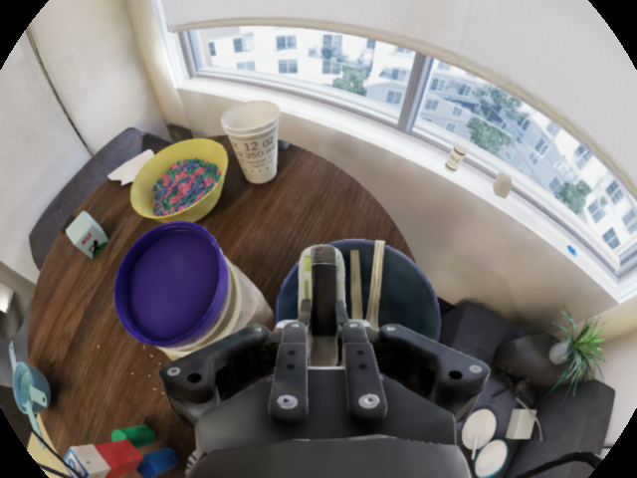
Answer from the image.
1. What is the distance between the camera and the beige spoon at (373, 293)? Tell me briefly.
The depth is 272 mm.
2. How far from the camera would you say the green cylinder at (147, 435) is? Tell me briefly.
185 mm, roughly.
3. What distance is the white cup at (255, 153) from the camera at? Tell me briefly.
Its depth is about 348 mm.
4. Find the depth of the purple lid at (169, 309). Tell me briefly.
It's roughly 149 mm from the lens.
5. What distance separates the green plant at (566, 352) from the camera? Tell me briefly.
Maybe 467 mm.
